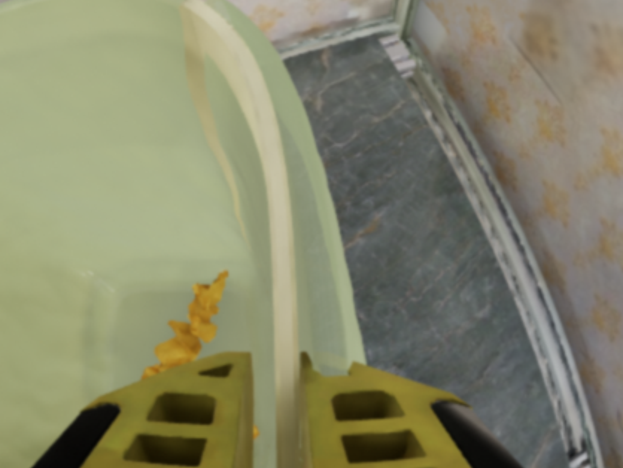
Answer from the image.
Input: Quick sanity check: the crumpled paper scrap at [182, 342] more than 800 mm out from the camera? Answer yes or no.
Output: no
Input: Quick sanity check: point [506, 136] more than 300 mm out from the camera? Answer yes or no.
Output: yes
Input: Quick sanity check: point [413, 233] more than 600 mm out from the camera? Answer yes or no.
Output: no
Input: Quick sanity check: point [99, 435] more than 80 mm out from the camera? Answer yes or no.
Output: no
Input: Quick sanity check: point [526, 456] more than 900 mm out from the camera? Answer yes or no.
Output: no
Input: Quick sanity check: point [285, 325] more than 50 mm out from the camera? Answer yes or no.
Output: yes
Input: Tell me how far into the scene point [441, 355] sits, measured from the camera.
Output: approx. 422 mm
